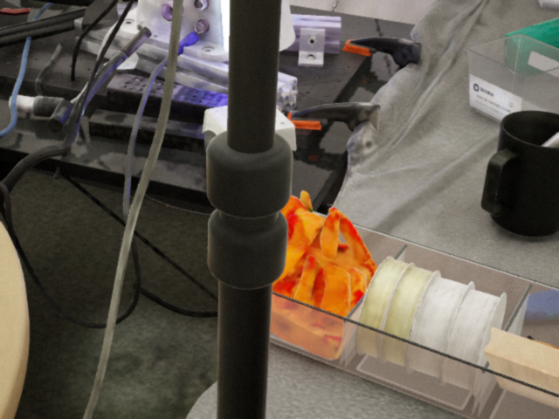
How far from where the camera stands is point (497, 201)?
36.78 inches

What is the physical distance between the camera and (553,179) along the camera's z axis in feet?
2.928

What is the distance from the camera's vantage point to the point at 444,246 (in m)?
0.918

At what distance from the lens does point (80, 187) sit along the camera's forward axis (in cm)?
143.2

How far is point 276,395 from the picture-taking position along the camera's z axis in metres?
0.729

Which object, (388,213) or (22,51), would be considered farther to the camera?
(22,51)

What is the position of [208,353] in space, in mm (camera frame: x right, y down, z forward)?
(-142, 287, 1881)

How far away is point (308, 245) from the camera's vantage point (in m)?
0.785

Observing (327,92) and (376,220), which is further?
(327,92)

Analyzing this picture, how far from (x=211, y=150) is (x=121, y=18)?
28.53 inches

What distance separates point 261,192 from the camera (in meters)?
0.357

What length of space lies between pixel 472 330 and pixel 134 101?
0.570 meters

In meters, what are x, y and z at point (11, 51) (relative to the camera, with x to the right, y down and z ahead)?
(-0.356, -0.211, 1.249)

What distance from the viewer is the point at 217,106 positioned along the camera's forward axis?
1084 mm

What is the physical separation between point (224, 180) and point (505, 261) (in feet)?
1.955

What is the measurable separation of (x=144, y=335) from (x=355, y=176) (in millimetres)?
1015

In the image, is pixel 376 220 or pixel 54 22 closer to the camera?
pixel 376 220
